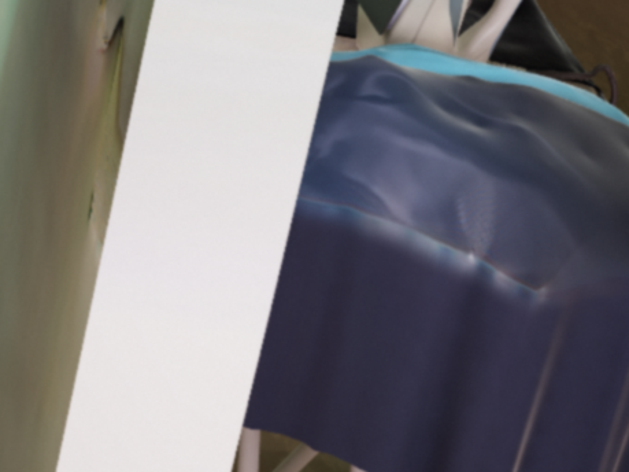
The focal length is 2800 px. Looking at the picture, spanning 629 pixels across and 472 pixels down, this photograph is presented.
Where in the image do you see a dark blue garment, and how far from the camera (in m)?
[609,361], 2.377 m

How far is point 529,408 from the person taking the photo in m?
2.339

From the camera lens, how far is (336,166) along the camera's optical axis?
2.299m

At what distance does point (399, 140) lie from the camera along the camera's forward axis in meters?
2.316

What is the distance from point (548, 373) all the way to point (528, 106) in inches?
9.64

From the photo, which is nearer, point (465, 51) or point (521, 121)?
point (521, 121)

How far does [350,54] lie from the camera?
2457 millimetres

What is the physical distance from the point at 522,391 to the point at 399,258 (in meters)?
0.160

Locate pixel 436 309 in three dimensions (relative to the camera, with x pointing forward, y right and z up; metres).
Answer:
(2.294, 0.100, -0.060)

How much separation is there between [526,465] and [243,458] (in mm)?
520

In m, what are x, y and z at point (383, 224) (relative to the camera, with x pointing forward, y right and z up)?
(2.268, 0.056, 0.009)

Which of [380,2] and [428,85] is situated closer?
[428,85]

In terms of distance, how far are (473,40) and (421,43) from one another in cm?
7.4

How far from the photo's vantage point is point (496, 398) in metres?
2.320

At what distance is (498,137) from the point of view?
2.362 metres

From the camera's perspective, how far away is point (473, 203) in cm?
230.0

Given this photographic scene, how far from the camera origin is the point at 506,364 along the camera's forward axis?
230.5 cm
